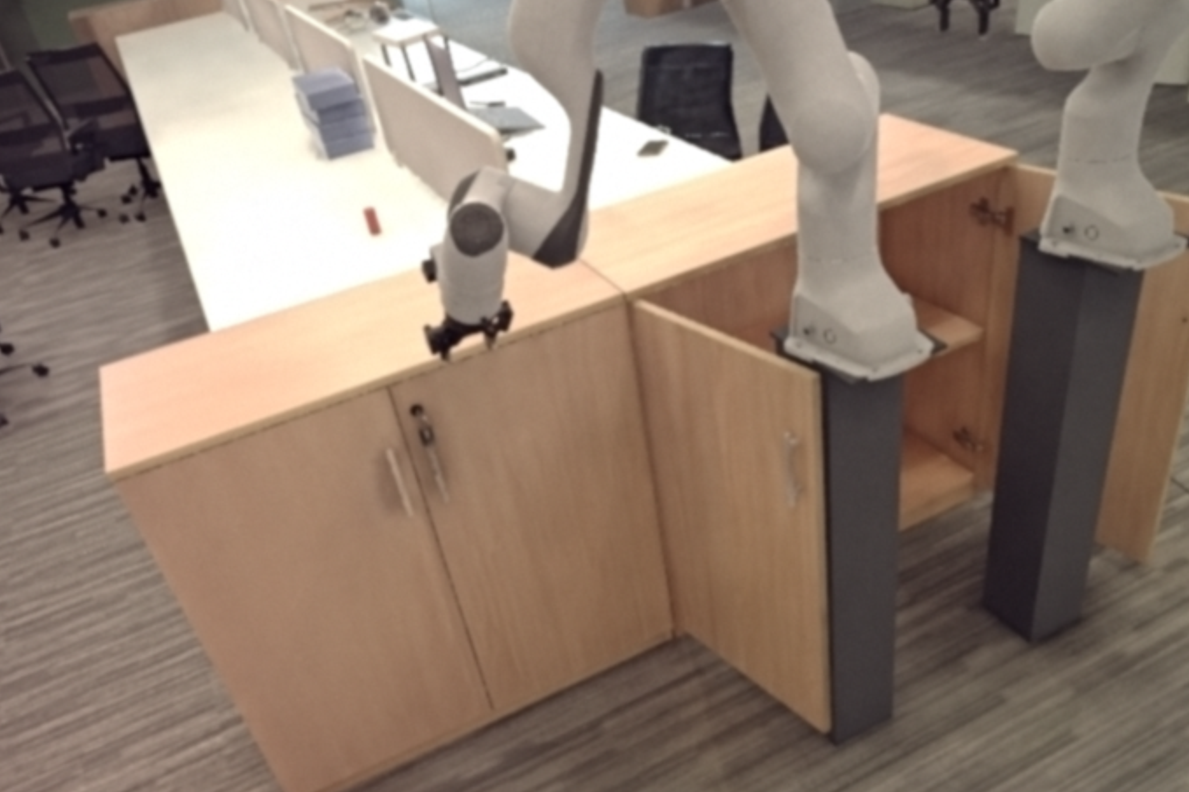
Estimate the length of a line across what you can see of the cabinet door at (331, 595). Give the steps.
Real size ≈ 44.4 cm
Endpoints: (201, 642), (442, 556)
Size in pixels = √((442 − 201)² + (642 − 556)²) = 256 px
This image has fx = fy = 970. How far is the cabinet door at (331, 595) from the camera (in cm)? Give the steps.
Depth = focal length × real size / size in pixels = 970 × 44.4 / 256 = 168.2 cm
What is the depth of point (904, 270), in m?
2.39
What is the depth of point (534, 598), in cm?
197.9
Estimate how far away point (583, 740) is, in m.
2.05
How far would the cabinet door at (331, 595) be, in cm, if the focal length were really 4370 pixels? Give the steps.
Depth = focal length × real size / size in pixels = 4370 × 44.4 / 256 = 757.9 cm
